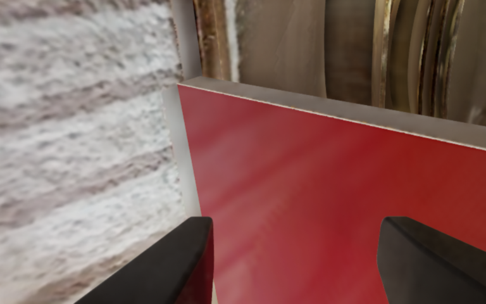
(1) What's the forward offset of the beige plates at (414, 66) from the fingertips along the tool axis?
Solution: The beige plates at (414, 66) are 19.4 cm ahead.
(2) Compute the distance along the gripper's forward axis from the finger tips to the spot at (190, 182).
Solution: 23.0 cm more.
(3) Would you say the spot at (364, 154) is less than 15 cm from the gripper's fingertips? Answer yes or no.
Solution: yes
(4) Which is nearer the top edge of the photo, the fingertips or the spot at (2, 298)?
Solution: The fingertips are closer to the top edge than the spot at (2, 298).
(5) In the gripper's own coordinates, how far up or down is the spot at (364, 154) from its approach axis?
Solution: In the gripper frame, the vertical correction needed to align with the spot at (364, 154) is 1.1 cm down.
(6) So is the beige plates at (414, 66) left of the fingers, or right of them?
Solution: For the beige plates at (414, 66), it's right.
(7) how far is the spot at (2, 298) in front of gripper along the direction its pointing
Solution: The spot at (2, 298) is 13.2 cm ahead.
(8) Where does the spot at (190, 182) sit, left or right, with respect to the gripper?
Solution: Should be left.
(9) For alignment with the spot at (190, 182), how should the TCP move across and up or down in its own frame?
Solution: Shift 5.3 cm to the left and 8.9 cm down.
